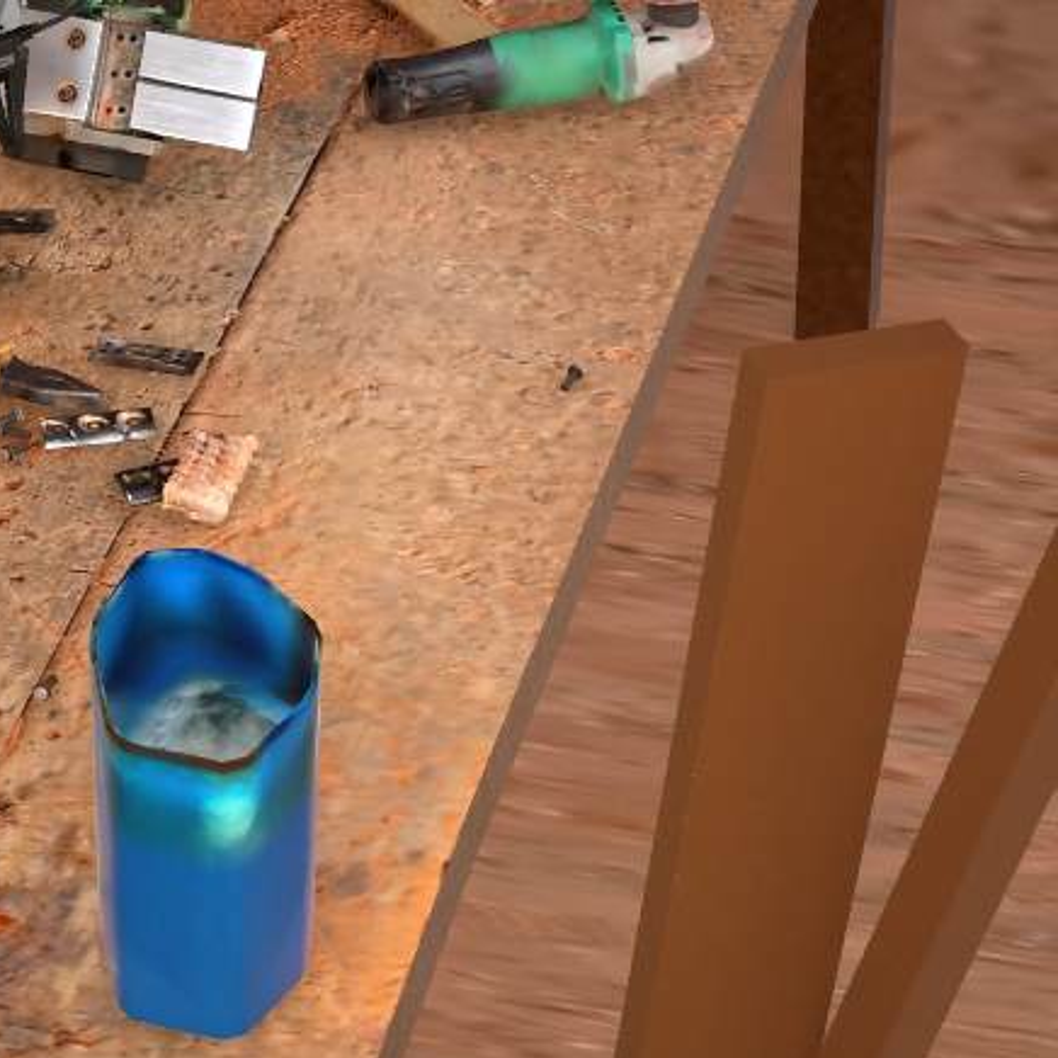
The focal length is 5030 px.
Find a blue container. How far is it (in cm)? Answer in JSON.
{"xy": [175, 709], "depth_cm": 320.3}
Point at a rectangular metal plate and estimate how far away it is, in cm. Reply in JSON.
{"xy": [112, 348], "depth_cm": 387.8}
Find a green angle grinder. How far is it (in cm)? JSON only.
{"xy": [624, 59], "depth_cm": 414.8}
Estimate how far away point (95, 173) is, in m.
4.052
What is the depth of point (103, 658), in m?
3.202
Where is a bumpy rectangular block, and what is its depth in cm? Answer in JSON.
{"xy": [222, 459], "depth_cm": 370.5}
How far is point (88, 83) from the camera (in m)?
4.038
